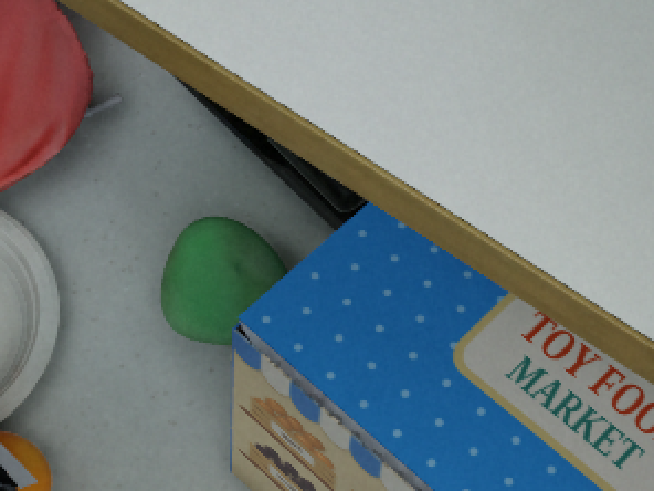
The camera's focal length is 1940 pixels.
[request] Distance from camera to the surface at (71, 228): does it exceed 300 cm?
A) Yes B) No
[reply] B
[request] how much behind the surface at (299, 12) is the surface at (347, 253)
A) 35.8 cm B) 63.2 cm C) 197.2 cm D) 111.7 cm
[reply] A
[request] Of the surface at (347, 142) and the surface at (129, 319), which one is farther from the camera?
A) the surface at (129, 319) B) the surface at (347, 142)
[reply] A
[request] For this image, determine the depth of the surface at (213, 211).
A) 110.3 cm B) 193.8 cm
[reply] A
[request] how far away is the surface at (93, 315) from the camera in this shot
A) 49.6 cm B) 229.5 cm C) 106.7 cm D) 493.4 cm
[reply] C
